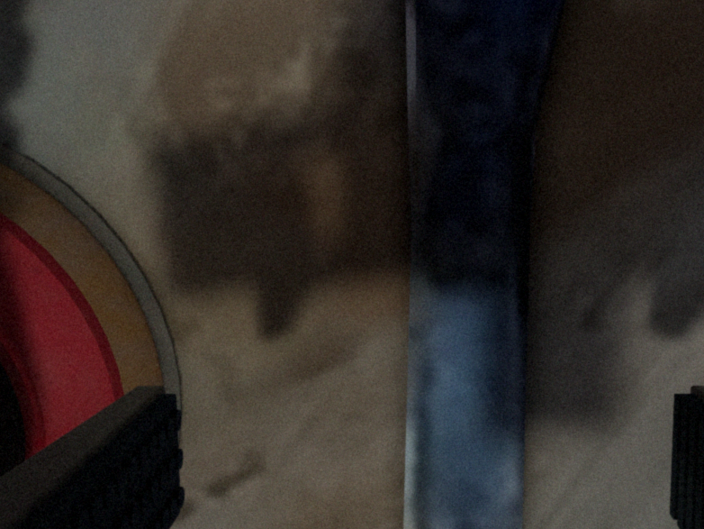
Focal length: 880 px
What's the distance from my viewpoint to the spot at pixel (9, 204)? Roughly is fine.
0.19m.
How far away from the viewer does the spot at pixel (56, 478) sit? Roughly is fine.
0.10m.
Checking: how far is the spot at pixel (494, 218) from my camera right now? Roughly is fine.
0.18m.
